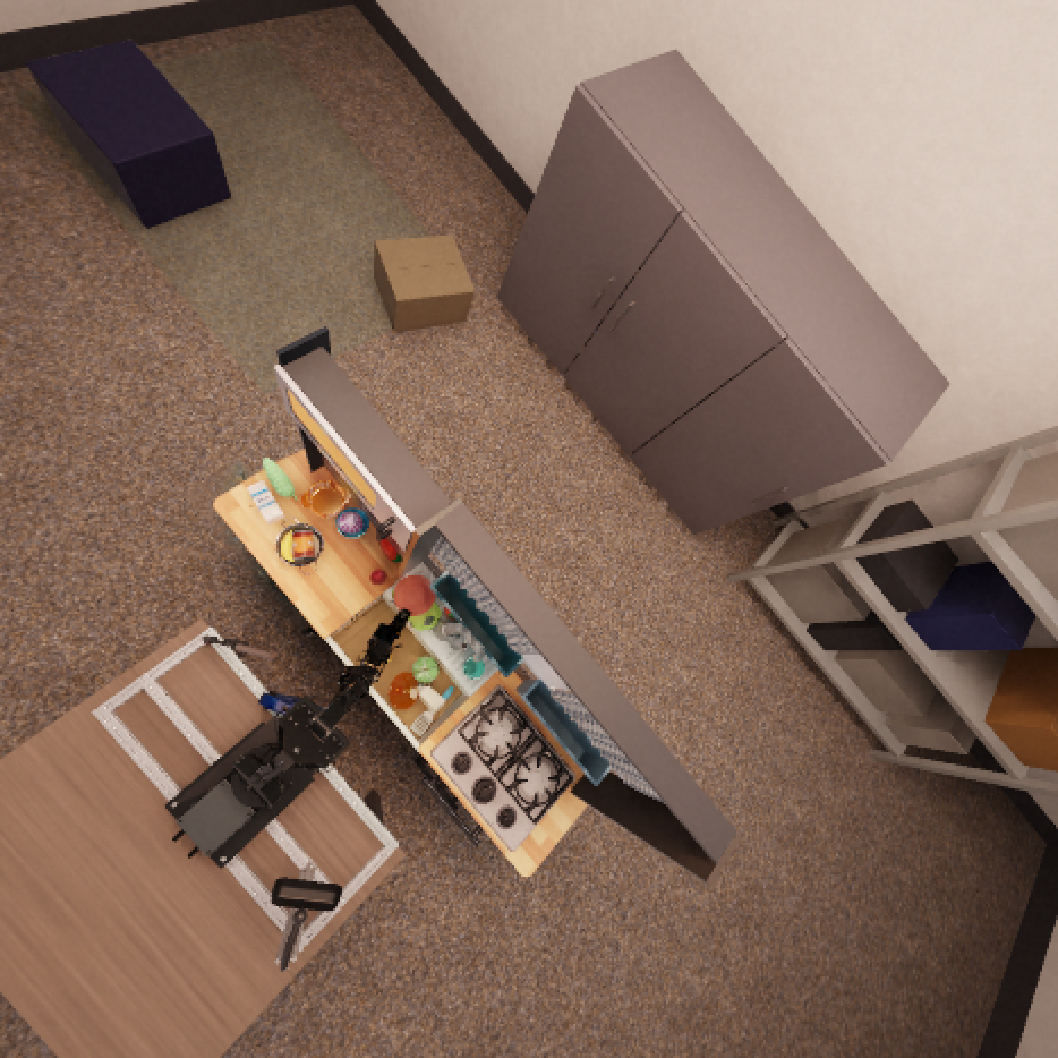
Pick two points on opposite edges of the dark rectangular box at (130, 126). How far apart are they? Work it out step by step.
Physical size ≈ 37.1 cm
Opposite edges: (90, 162), (175, 88)
Apparent size = sqrt((175 - 90)^2 + (162 - 88)^2) = 113 px
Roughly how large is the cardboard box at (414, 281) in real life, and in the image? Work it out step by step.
Physical size ≈ 35.3 cm
Opposite edges: (377, 287), (468, 274)
Apparent size = sqrt((468 - 377)^2 + (287 - 274)^2) = 92 px
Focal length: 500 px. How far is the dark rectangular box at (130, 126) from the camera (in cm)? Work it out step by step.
Depth = focal length * physical size / apparent size = 500 * 37.1 / 113 = 164.2 cm
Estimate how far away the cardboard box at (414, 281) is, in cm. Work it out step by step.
Depth = focal length * physical size / apparent size = 500 * 35.3 / 92 = 191.8 cm
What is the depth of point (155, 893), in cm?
91.4
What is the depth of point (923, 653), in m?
1.69
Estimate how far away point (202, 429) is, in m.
1.63
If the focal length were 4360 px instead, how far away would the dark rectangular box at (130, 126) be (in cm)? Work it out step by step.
Depth = focal length * physical size / apparent size = 4360 * 37.1 / 113 = 1431.5 cm
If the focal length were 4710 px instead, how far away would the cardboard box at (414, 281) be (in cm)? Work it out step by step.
Depth = focal length * physical size / apparent size = 4710 * 35.3 / 92 = 1807.2 cm
